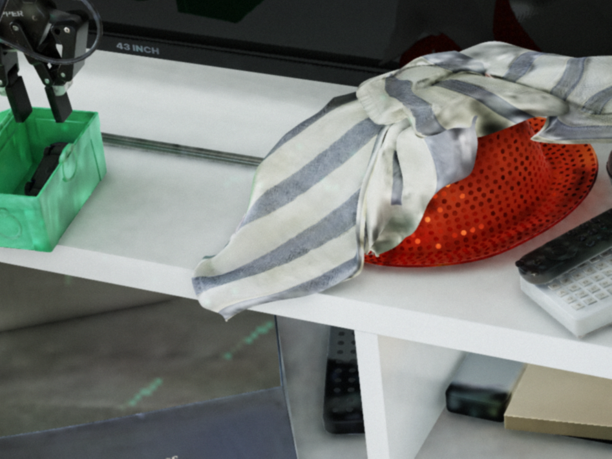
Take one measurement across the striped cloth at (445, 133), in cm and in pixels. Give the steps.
Actual size ≈ 37.3 cm
Opposite edges: (199, 262), (594, 56)
Size in pixels = √((594 − 199)² + (262 − 56)²) = 445 px
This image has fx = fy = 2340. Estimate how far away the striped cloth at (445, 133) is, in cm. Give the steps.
Distance = focal length × actual size ÷ size in pixels = 2340 × 37.3 ÷ 445 = 196.1 cm
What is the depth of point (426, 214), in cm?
193.7
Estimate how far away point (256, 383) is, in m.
2.15
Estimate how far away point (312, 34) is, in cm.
212.3
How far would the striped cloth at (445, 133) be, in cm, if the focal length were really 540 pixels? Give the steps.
Distance = focal length × actual size ÷ size in pixels = 540 × 37.3 ÷ 445 = 45.3 cm
